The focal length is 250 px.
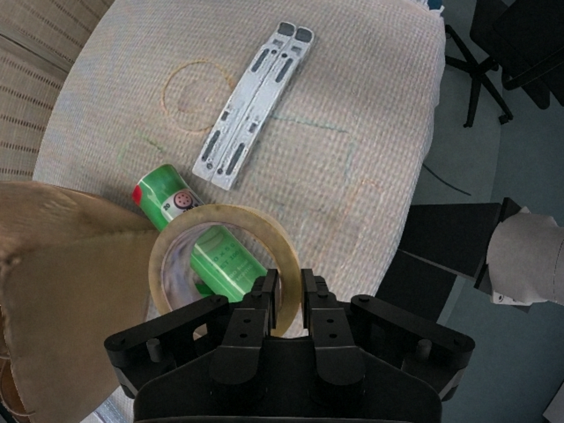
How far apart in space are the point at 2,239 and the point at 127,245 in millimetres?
154

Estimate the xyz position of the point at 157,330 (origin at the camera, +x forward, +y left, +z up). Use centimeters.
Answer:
(7.6, 4.5, -4.3)

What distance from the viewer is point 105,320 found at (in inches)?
9.07

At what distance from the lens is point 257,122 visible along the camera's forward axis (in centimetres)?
31.9

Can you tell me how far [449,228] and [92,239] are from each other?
60.5 cm

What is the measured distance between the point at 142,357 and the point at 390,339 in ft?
0.299

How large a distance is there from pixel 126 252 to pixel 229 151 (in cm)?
18.5

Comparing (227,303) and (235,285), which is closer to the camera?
(227,303)

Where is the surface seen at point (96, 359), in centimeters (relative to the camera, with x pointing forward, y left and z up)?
(21.6, 23.7, -18.9)

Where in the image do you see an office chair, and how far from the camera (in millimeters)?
[487,28], 529 millimeters

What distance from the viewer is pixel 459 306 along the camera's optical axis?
103.3 centimetres

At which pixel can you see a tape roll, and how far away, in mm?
(268, 233), 139 mm

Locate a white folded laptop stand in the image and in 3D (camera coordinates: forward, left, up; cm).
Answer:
(278, 62), at (31.7, 0.4, 21.7)

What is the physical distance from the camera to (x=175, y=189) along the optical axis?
0.929 feet

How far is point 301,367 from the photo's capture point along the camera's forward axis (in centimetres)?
6.3

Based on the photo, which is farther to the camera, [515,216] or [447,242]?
[447,242]

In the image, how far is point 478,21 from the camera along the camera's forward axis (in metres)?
0.537

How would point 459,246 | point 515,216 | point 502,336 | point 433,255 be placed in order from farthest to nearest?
point 502,336
point 433,255
point 459,246
point 515,216

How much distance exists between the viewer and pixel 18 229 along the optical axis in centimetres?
12.1

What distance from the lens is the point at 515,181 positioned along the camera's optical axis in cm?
100.7
